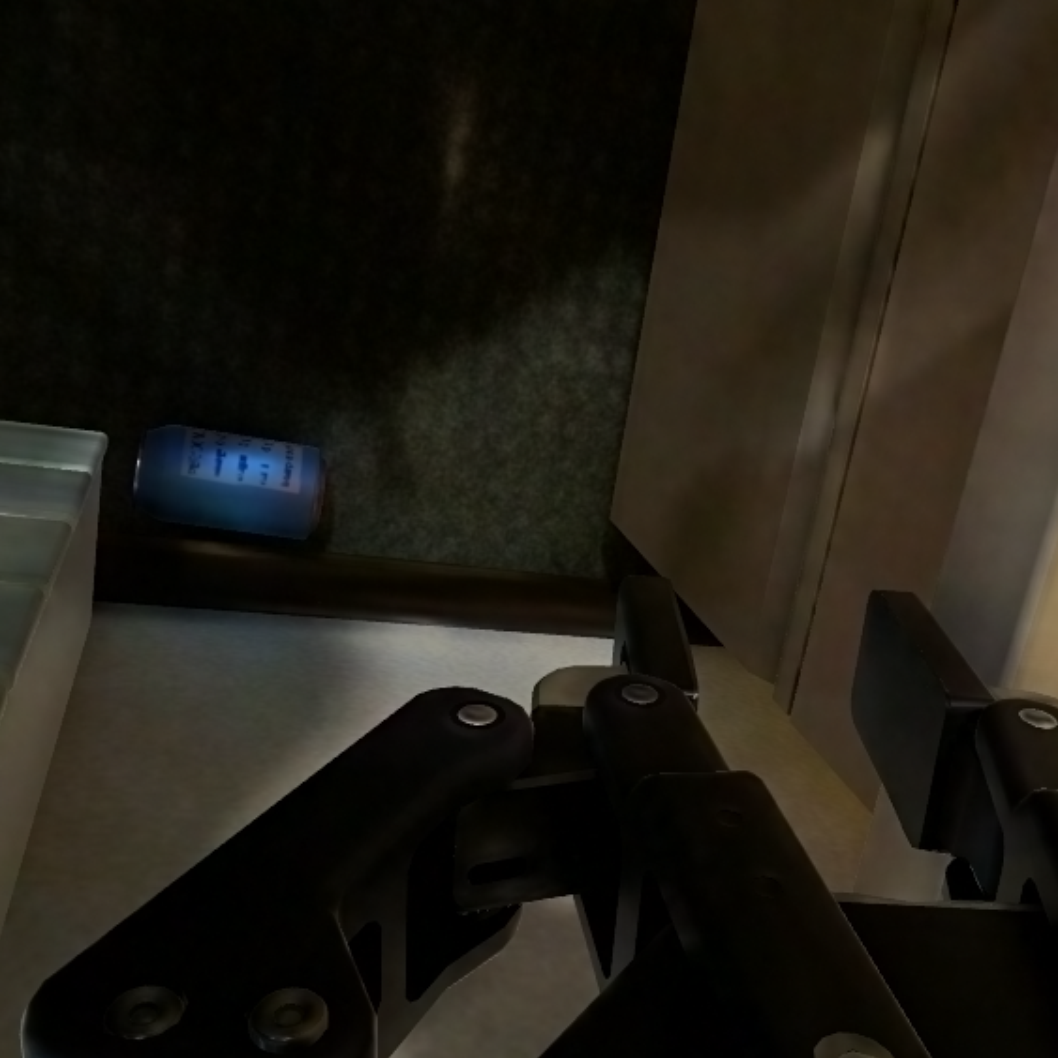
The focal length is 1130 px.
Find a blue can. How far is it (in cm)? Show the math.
Location: (233, 491)
Endpoints: (135, 467), (322, 496)
Size in pixels = √((322 - 135)² + (496 - 467)²) = 189 px
Physical size ≈ 12.1 cm
Depth = focal length · physical size / size in pixels = 1130 · 12.1 / 189 = 72.3 cm
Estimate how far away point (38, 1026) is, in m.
0.07
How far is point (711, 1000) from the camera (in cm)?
8.0
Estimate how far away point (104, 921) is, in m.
0.44
